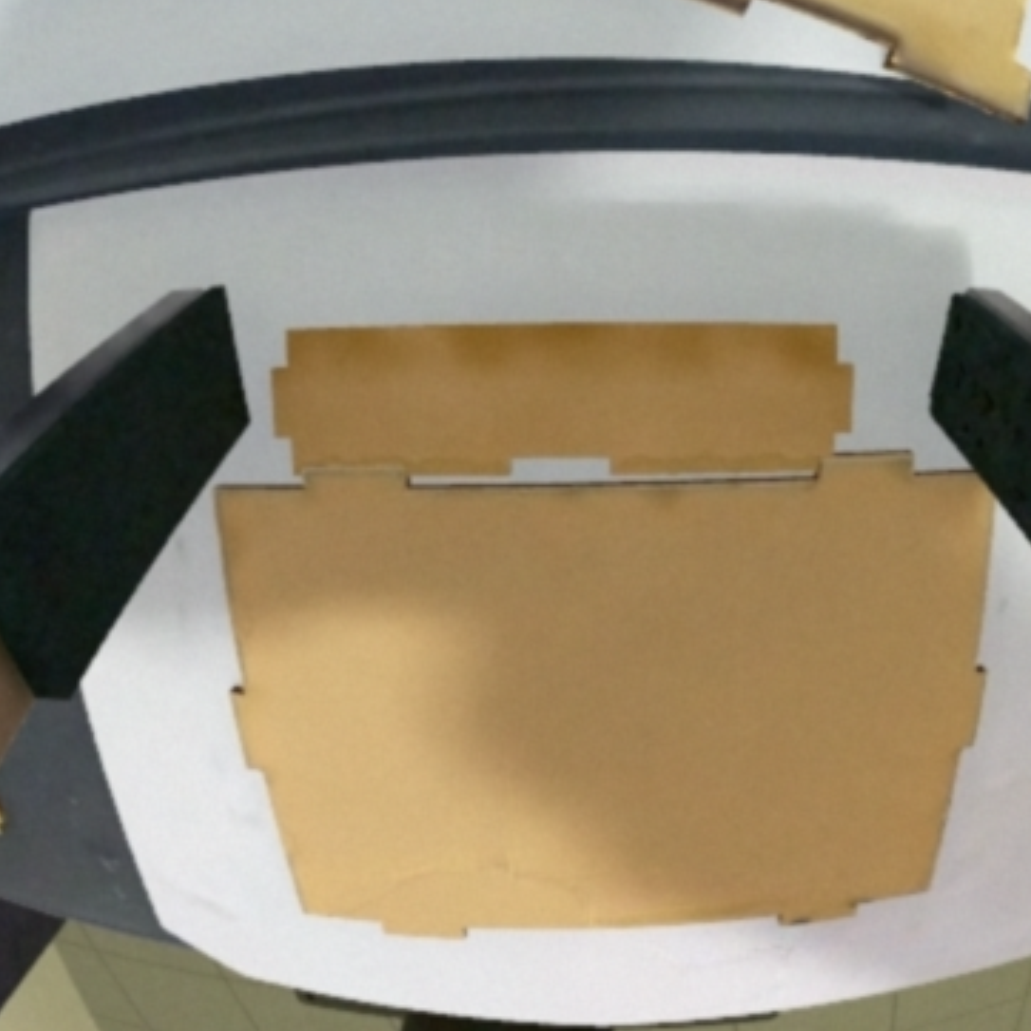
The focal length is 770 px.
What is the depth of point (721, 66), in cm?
8.6
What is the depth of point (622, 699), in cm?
11.0
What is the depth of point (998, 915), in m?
0.13
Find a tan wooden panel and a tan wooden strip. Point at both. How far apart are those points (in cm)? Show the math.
Tan wooden panel: pixel (801, 676), depth ≈ 11.1 cm
Tan wooden strip: pixel (391, 394), depth ≈ 10.3 cm
Offset across the image ≈ 7.4 cm
Depth offset = 11.1 - 10.3 = 0.8 cm
Distance = √(offset across the image² + depth offset²) = √(7.4² + 0.8²) = 7.4 cm
